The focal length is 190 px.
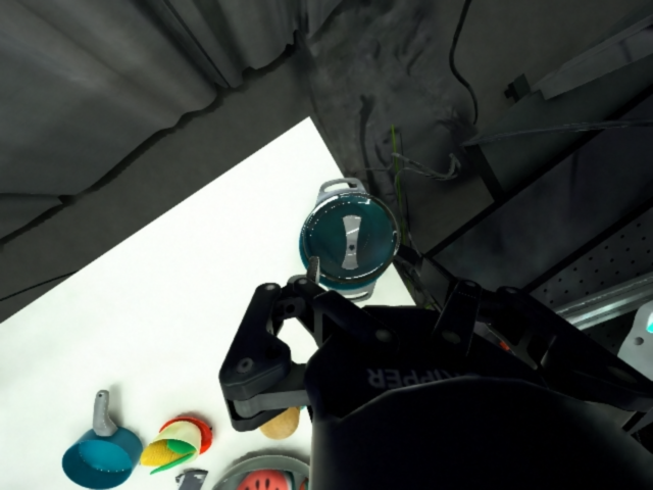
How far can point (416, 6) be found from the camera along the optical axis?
2.871 feet

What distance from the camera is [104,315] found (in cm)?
30.4

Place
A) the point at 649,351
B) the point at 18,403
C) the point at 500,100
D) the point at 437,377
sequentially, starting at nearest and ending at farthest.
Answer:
1. the point at 437,377
2. the point at 649,351
3. the point at 18,403
4. the point at 500,100

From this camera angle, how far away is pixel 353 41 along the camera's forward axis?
888 mm

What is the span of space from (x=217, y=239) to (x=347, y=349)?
0.924ft

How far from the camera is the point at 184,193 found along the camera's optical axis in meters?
0.98

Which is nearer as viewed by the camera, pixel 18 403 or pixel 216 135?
pixel 18 403

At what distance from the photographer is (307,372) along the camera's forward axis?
67 millimetres

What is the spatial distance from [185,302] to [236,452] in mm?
339

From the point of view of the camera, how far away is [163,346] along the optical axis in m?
0.32

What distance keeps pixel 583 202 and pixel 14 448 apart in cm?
104.1

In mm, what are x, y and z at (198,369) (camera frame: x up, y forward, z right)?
(-220, 335, -228)

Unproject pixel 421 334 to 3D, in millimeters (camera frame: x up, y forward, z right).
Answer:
(-38, 80, 40)

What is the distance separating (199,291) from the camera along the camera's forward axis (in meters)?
0.30

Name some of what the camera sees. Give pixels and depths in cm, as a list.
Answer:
- teal frying pan (103, 453): 35.8 cm
- yellow corn (161, 454): 30.4 cm
- cream bowl (183, 431): 32.2 cm

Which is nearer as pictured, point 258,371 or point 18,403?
point 258,371

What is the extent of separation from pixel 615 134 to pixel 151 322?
28.74 inches

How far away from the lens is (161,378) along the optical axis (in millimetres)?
335
